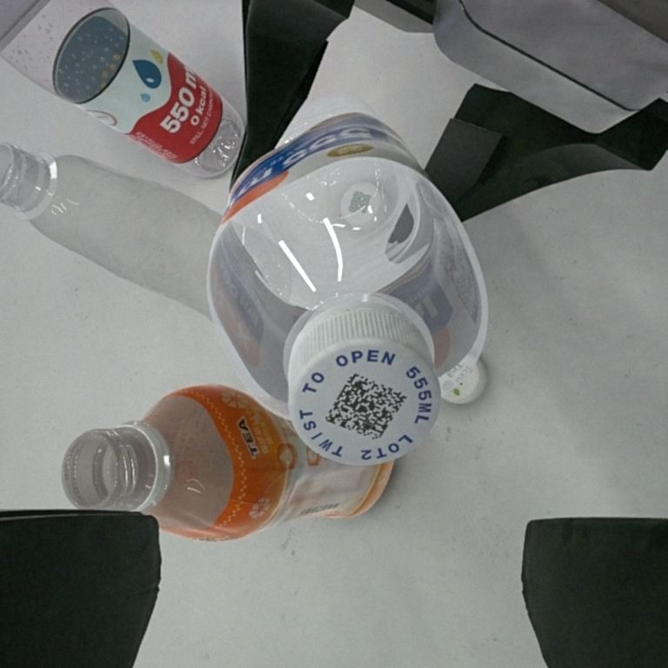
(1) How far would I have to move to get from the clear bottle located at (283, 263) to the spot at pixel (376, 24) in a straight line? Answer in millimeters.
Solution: 370
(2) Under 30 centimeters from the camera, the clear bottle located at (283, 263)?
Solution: yes
